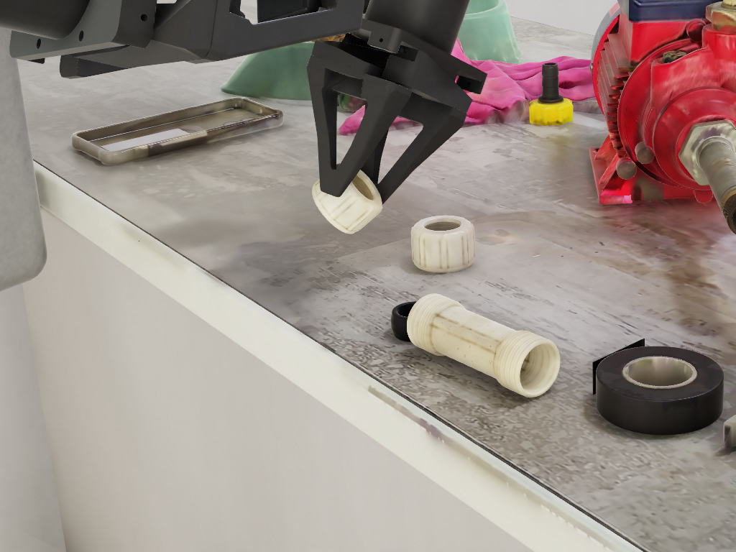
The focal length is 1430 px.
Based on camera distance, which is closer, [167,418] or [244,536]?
[244,536]

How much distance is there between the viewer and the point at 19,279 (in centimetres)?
109.7

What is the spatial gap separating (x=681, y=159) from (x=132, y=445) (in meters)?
1.268

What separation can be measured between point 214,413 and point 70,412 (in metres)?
0.595

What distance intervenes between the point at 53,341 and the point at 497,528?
116.6cm

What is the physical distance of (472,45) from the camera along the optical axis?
133.5 cm

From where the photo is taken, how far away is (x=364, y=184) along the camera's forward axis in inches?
34.71

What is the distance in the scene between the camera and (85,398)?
6.957 ft

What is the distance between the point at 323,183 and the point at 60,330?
136.6 centimetres

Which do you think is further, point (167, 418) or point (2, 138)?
point (167, 418)

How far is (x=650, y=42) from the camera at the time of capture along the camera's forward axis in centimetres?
93.5

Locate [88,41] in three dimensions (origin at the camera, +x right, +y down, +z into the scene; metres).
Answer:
(-0.100, -0.084, 0.511)

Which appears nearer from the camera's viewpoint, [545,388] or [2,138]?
[545,388]

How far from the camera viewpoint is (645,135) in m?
0.902

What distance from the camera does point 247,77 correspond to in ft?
4.306

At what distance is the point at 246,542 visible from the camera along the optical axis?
5.562 ft

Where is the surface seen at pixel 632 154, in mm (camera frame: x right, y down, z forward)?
(176, -81, 951)
